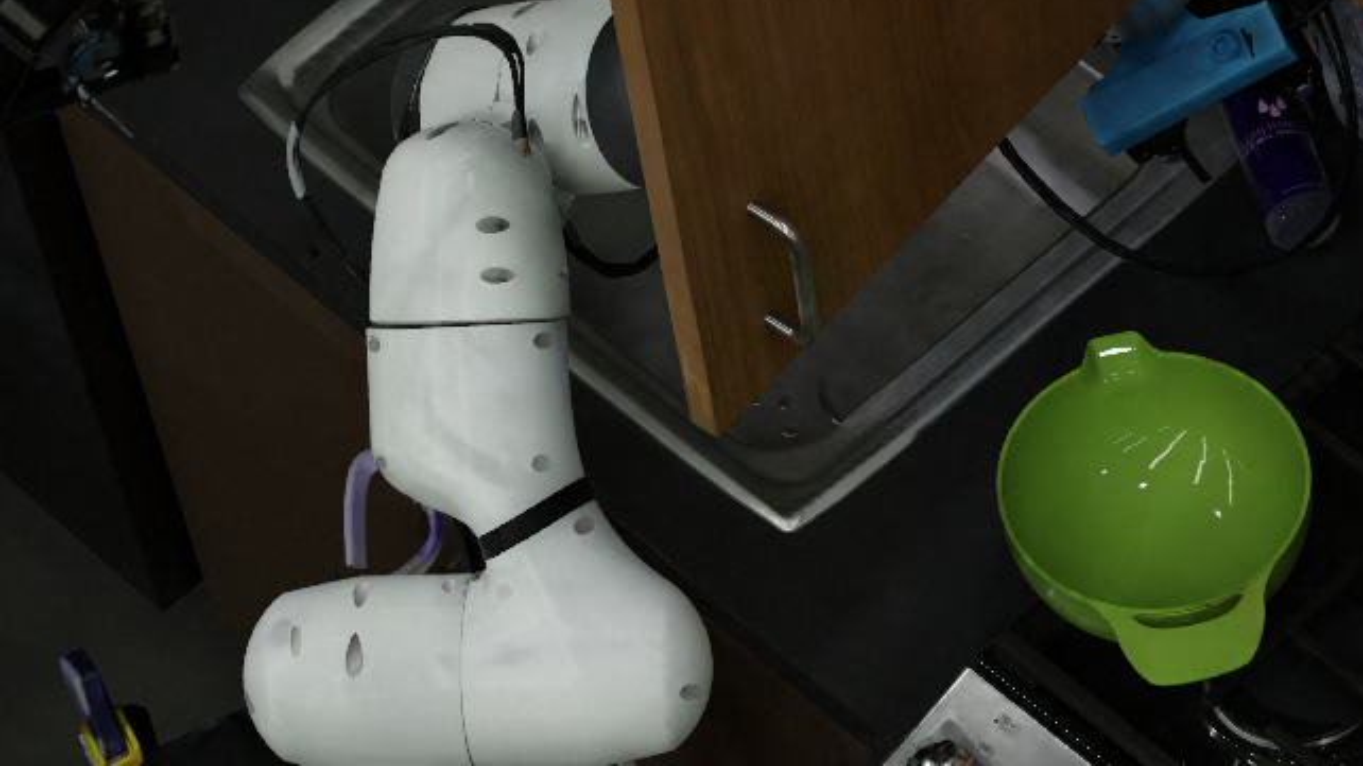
Guess how far the green colander bowl at column 1213, row 514 is from the lens. Round it. Write numbers in words.
Three hundred sixty-eight centimetres.
For a two-finger grasp, how wide is the green colander bowl at column 1213, row 514? Round it. Write numbers in words.
Nineteen centimetres.
